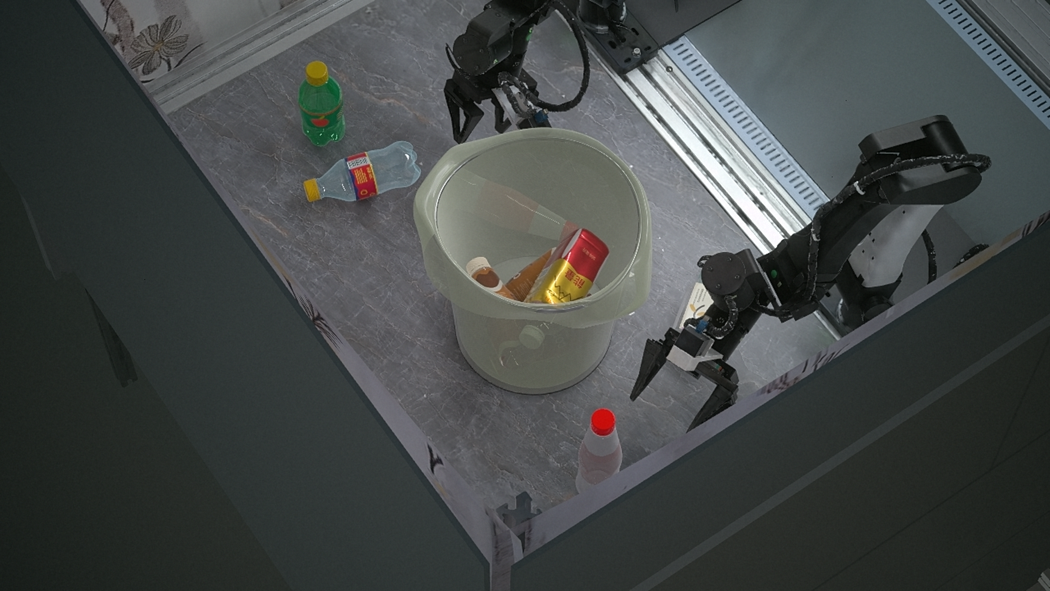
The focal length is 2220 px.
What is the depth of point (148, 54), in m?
3.212
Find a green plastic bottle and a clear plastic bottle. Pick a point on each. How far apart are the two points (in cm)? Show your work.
Green plastic bottle: pixel (315, 113), depth ~ 307.5 cm
Clear plastic bottle: pixel (367, 174), depth ~ 306.8 cm
Difference across the image ~ 11.1 cm
Depth difference = 307.5 - 306.8 = 0.7 cm
Straight-line distance = sqrt(difference across the image**2 + depth difference**2) = sqrt(11.1**2 + 0.7**2) = 11.1 cm
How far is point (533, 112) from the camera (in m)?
2.923
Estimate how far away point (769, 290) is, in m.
2.777
